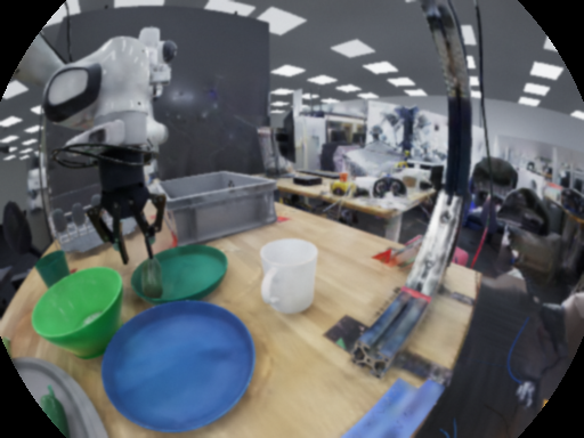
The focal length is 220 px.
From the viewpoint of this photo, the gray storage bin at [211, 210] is 47.8 cm away.
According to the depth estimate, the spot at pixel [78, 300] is 20.2 cm from the camera.
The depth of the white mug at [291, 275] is 24.3 cm.
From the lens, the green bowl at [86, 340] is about 13.0 cm away.
